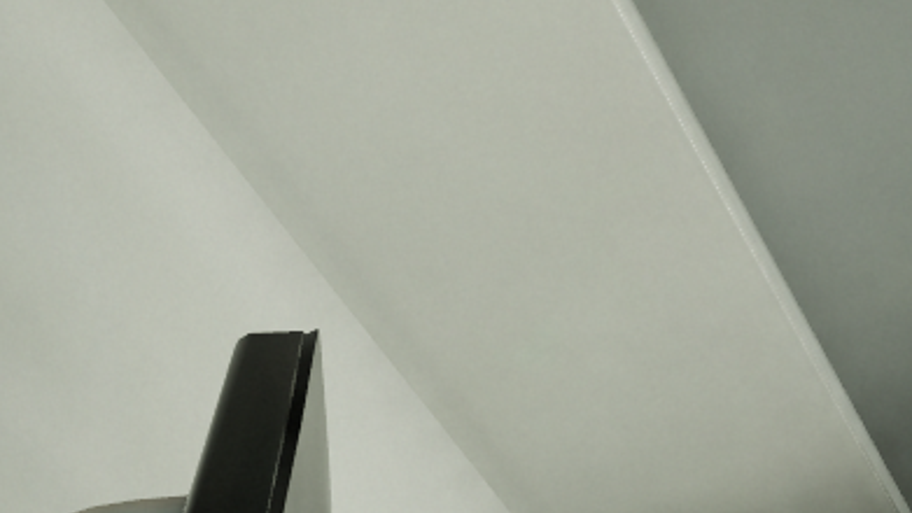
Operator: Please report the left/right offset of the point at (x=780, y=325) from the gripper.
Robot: It comes to 6.2 cm to the right.
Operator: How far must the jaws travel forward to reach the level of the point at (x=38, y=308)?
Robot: It's 15.8 cm.
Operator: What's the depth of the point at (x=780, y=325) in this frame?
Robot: I'd estimate 50.3 cm.
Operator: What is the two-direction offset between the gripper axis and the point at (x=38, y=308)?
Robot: Aligning the claw with the point at (x=38, y=308) in the gripper's own frame takes 11.3 cm to the left and 5.9 cm down.
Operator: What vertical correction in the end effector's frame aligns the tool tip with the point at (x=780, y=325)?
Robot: Move 12.8 cm down.
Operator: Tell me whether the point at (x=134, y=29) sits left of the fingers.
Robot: yes
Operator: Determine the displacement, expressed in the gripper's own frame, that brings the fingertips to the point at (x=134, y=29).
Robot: Move 11.0 cm to the left, 3.1 cm down and 27.0 cm forward.
